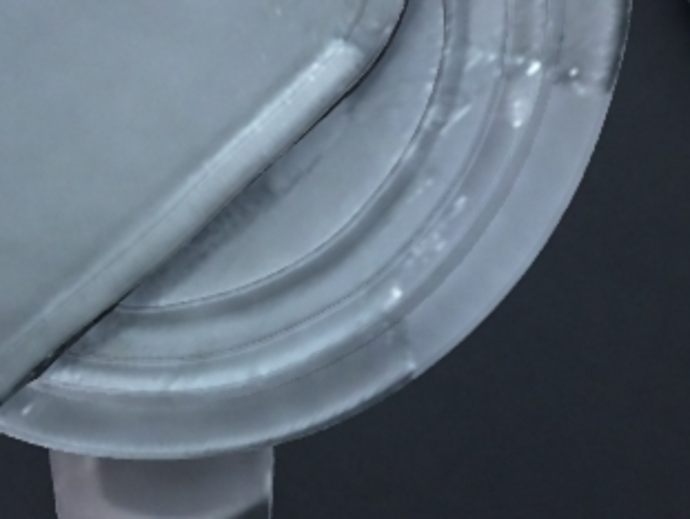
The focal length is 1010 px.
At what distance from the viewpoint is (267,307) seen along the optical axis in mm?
97

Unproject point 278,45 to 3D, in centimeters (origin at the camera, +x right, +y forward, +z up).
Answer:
(-0.6, 8.8, 1.8)

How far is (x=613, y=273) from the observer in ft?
1.172

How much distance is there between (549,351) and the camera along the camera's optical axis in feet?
1.176

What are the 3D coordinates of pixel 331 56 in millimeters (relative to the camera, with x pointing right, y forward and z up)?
(-1, 89, 17)

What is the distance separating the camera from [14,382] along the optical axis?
91mm

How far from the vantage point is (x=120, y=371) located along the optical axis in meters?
0.096

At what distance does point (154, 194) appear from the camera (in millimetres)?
89

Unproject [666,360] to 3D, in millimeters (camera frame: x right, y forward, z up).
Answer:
(105, 366, -35)

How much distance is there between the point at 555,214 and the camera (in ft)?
0.334

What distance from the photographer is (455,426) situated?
35.8cm

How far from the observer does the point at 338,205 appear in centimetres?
9.7
